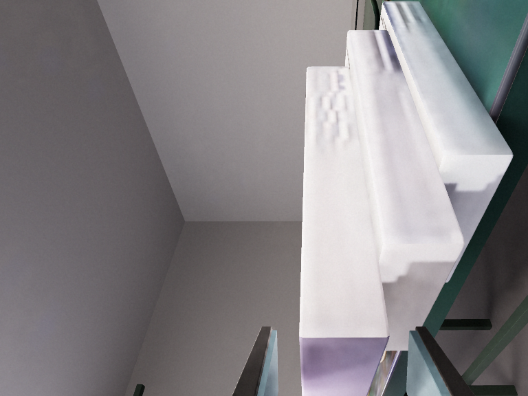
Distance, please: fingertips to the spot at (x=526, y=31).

15.5 centimeters in a straight line.

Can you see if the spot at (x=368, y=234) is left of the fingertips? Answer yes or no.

no

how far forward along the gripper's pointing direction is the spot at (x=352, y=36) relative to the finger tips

Around 13.5 centimeters to go.

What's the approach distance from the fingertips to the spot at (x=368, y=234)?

Approx. 0.7 centimeters.

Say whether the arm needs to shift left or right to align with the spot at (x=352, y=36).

For the spot at (x=352, y=36), it's right.

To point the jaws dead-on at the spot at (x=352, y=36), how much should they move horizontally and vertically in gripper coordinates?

It's 1.5 centimeters to the right and 16.4 centimeters up.

